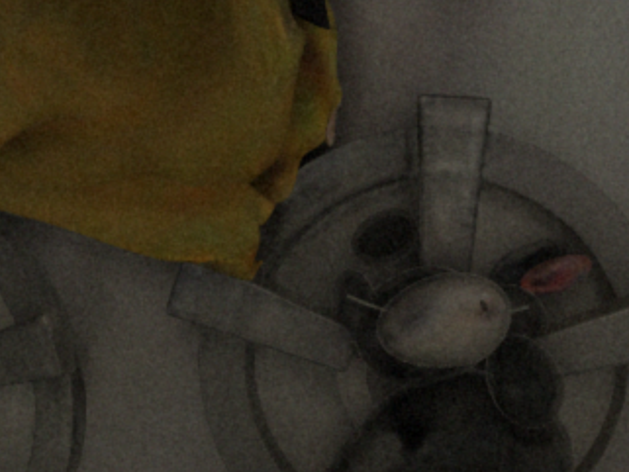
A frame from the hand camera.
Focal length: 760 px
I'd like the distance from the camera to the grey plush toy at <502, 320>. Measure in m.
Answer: 0.163 m
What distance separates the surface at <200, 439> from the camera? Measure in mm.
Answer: 213 mm
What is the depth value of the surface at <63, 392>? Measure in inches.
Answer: 8.2 in
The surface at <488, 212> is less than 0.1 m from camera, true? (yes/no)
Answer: No
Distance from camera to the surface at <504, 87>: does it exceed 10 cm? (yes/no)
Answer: Yes
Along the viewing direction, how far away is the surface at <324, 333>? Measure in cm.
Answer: 18.2 cm
